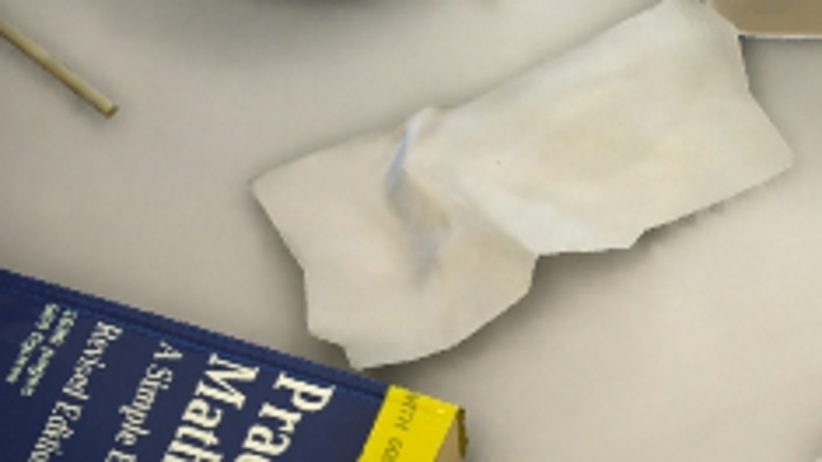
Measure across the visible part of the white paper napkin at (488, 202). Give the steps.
Actual size ≈ 18.7 cm
Opposite edges: (304, 281), (748, 91)
Size in pixels = sqrt((748 - 304)^2 + (281 - 91)^2) = 483 px
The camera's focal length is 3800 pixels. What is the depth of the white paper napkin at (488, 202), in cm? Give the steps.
Distance = focal length * actual size / size in pixels = 3800 * 18.7 / 483 = 147.1 cm
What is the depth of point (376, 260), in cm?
141.6
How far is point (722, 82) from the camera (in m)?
1.48
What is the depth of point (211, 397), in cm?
134.7
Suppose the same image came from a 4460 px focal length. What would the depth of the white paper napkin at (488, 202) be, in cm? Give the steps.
Distance = focal length * actual size / size in pixels = 4460 * 18.7 / 483 = 172.7 cm
